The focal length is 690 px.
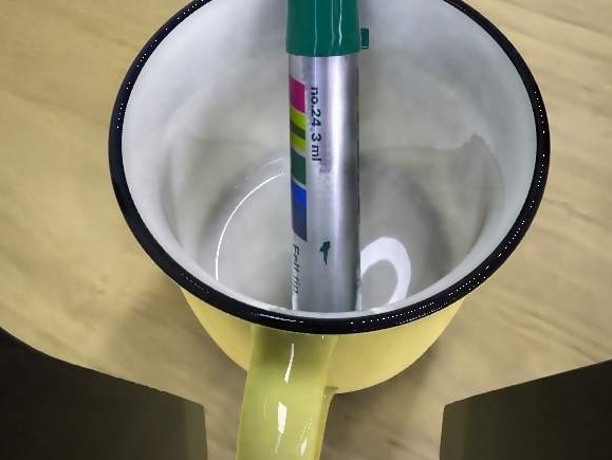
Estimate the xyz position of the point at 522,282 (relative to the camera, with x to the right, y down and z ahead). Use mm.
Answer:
(71, 17, 227)

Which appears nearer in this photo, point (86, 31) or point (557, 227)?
point (557, 227)

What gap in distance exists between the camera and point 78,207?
0.788ft

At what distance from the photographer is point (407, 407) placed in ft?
0.69

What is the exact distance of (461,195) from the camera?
20.0cm

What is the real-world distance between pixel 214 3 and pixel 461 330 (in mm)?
124

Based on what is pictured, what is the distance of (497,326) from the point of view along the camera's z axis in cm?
22.1

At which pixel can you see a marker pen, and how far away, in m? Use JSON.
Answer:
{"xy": [330, 102], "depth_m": 0.165}

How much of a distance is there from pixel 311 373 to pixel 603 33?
0.673ft

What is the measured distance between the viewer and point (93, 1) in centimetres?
28.0

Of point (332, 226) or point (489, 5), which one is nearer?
point (332, 226)

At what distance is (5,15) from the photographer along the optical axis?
0.910 ft

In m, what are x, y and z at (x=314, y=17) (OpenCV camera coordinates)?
(0.002, -0.048, 0.158)

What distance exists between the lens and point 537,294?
22.5 cm

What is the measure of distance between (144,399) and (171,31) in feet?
0.36

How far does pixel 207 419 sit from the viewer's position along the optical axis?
209 millimetres

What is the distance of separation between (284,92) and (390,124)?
0.03 meters

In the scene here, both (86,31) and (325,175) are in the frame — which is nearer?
(325,175)
